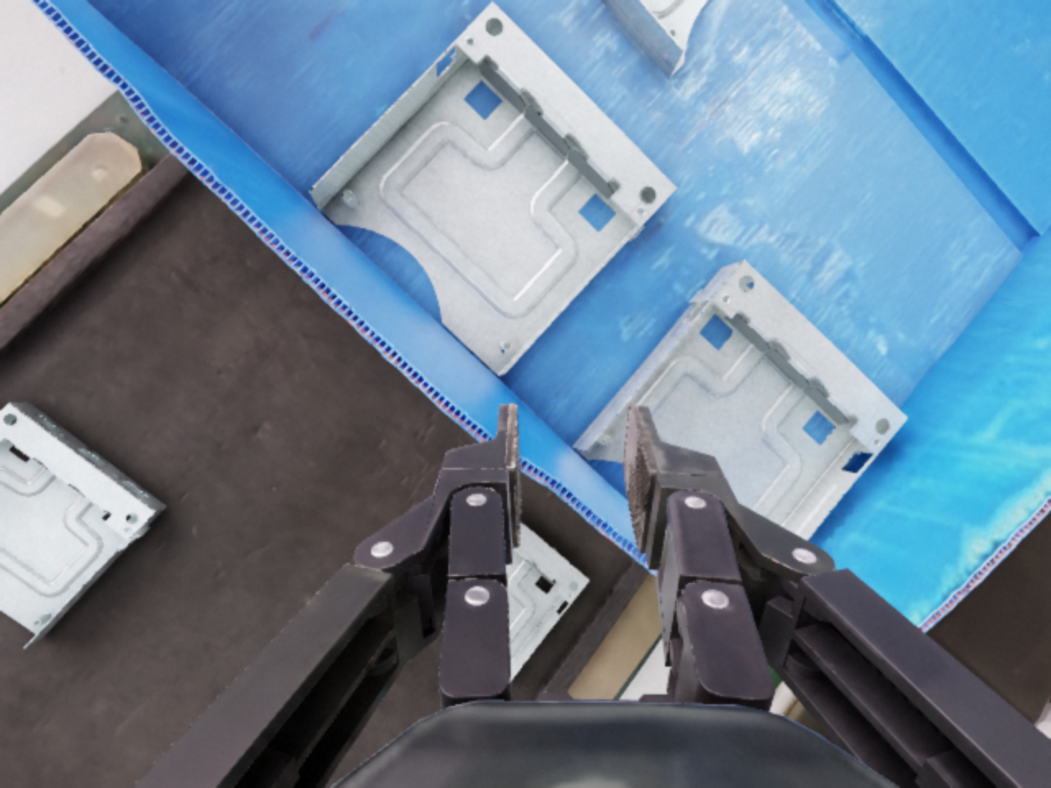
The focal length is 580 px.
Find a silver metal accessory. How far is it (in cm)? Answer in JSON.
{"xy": [493, 255], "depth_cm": 27.5}
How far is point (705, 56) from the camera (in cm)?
28.6
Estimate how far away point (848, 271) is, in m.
0.301
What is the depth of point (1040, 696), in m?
0.357
